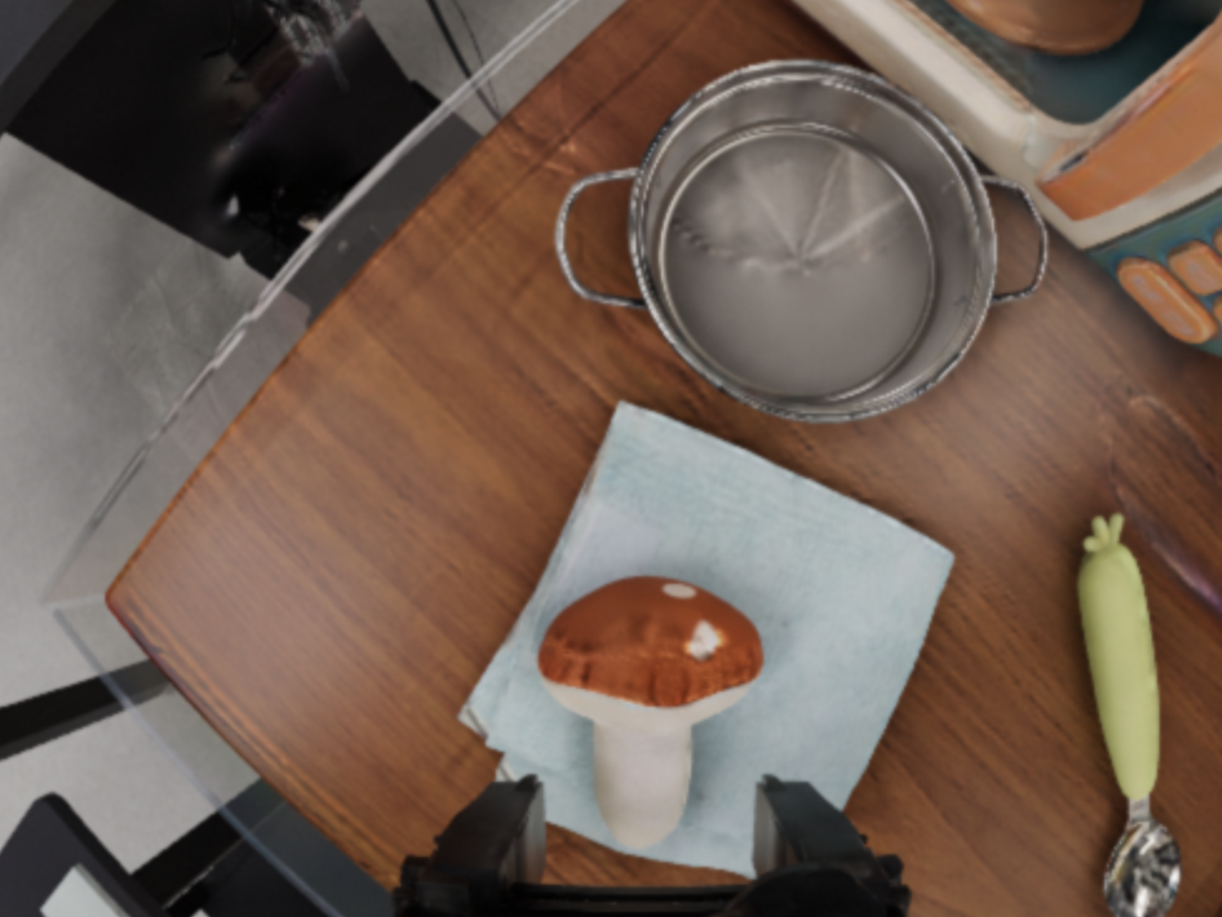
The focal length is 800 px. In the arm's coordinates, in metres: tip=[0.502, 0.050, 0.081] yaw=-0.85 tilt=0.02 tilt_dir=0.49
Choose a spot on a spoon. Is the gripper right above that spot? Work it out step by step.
Spoon: pixel (1148, 888)
Where the gripper would land: (649, 807)
Gap right in the picture: about 0.174 m
Gap up in the picture: about -0.067 m
Picture right, in the arm's axes = (cos(yaw), sin(yaw)) = (cos(-0.85), sin(-0.85)) = (0.660, -0.751)
Picture up, in the arm's axes = (-sin(yaw), cos(yaw)) = (0.751, 0.660)
Move = gap right * picture right + gap up * picture up = 0.174 * (0.660, -0.751) + (-0.067) * (0.751, 0.660) = (0.065, -0.175) m
New position = tip + move = (0.502, 0.050) + (0.065, -0.175) = (0.567, -0.125) m
Length of the move = sqrt(0.065^2 + (-0.175)^2) = 0.187 m
Lined up (within 0.02 m)? 0.187 >= 0.02, so no
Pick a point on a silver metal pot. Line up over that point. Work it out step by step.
Silver metal pot: pixel (802, 256)
Where the gripper would land: (649, 807)
Gap right in the picture: about 0.046 m
Gap up in the picture: about 0.150 m
Picture right, in the arm's axes = (cos(yaw), sin(yaw)) = (cos(-0.85), sin(-0.85)) = (0.660, -0.751)
Picture up, in the arm's axes = (-sin(yaw), cos(yaw)) = (0.751, 0.660)
Move = gap right * picture right + gap up * picture up = 0.046 * (0.660, -0.751) + 0.150 * (0.751, 0.660) = (0.143, 0.064) m
New position = tip + move = (0.502, 0.050) + (0.143, 0.064) = (0.645, 0.114) m
Length of the move = sqrt(0.143^2 + 0.064^2) = 0.157 m
Already lined up (within 0.02 m)? 0.157 >= 0.02, so no
